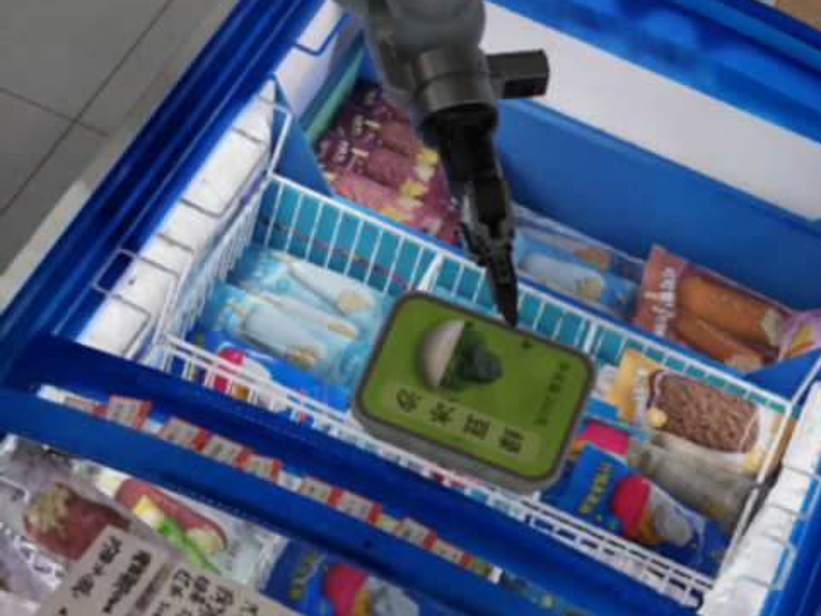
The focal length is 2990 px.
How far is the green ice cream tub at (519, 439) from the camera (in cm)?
246.7
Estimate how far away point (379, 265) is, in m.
3.034
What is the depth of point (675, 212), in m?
3.219
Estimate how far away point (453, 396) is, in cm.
245.6
